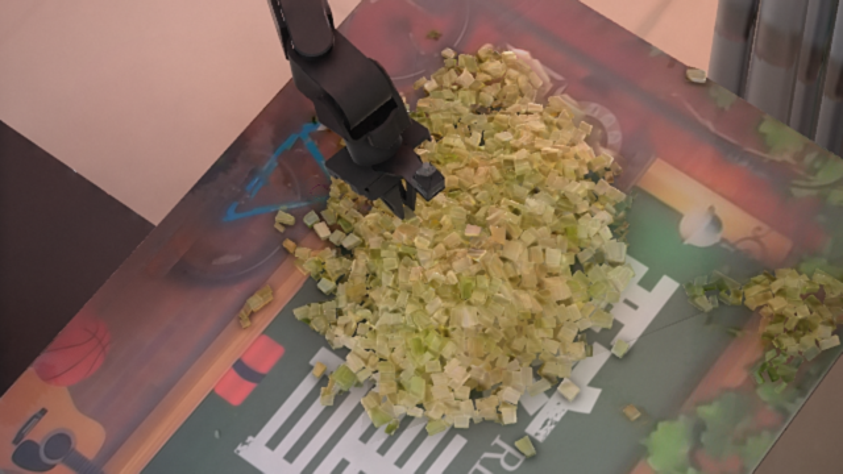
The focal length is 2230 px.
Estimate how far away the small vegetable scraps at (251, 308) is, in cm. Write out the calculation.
True size ≈ 5.1 cm
Edges: (240, 322), (269, 288)
Apparent size = √((269 - 240)² + (322 - 288)²) = 45 px
Distance = focal length · true size / apparent size = 2230 · 5.1 / 45 = 252.7 cm
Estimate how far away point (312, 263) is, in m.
2.464
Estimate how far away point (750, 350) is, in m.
2.400
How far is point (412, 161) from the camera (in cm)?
231.2
